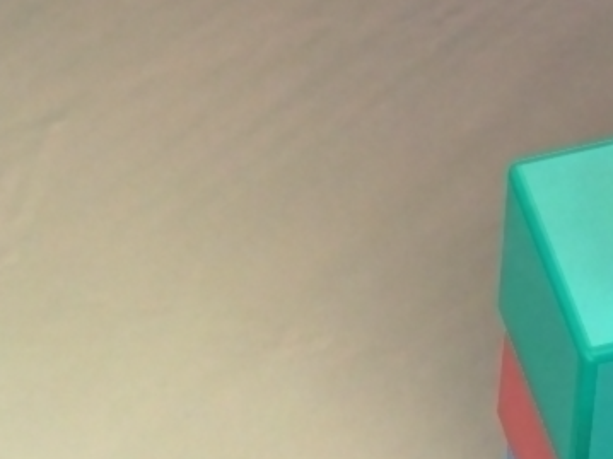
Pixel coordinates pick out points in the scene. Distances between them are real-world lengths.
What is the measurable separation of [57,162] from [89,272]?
1.9cm

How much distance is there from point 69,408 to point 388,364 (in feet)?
0.14

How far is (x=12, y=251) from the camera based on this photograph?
0.67m

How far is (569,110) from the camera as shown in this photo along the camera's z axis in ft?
2.23

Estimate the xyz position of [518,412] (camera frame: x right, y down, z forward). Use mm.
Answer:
(26, 22, 601)

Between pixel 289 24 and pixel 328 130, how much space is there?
20mm

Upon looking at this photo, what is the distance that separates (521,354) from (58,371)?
9.3 centimetres

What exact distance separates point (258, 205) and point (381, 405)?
0.04 meters

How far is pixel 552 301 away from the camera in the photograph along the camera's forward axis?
55.9 cm

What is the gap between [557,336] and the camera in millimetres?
560

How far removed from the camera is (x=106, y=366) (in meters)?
0.65

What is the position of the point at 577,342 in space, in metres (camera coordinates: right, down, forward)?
(0.030, 0.013, 0.552)

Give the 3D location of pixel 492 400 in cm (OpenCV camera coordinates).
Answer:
(2.4, 2.2, 65.0)

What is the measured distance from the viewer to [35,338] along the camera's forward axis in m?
0.66

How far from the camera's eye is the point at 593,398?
55.6 cm

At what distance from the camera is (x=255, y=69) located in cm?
68.5

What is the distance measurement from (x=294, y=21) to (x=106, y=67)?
2.7cm

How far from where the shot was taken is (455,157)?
2.215 ft
